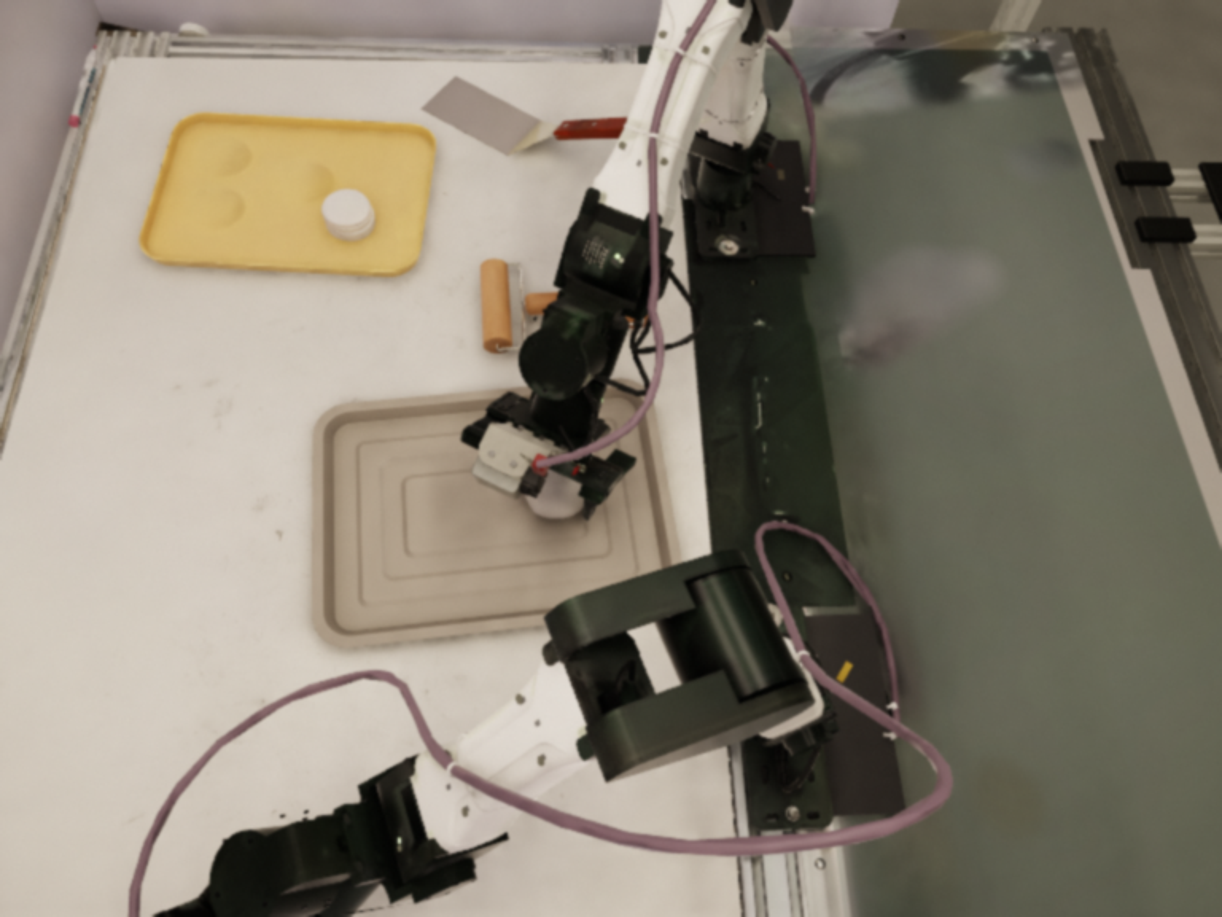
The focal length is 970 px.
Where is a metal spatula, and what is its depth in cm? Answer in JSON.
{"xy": [506, 131], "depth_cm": 119.2}
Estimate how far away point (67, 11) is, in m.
1.176
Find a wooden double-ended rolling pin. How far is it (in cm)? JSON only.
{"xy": [495, 312], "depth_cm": 103.2}
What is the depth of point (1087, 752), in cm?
87.8
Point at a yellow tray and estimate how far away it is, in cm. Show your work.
Location: (206, 207)
Opposite edges: (154, 187), (427, 202)
Size in the image = sqrt((427 - 154)^2 + (202 - 187)^2) = 273 px
True size ≈ 31.5 cm
Depth = focal length * true size / size in the image = 970 * 31.5 / 273 = 111.9 cm
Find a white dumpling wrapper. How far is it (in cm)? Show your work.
Location: (342, 210)
Opposite edges: (321, 208), (370, 208)
Size in the image = 370 - 321 = 49 px
True size ≈ 5.5 cm
Depth = focal length * true size / size in the image = 970 * 5.5 / 49 = 108.9 cm
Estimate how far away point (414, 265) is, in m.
1.088
